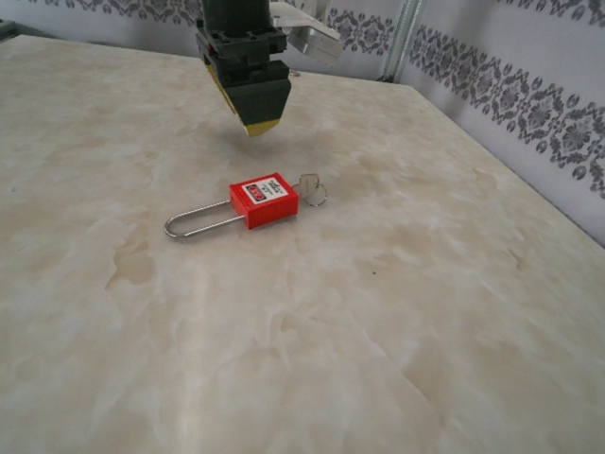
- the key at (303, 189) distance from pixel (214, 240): 92 millimeters.
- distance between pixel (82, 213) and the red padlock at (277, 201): 146 millimeters.
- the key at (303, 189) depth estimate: 300 millimeters.
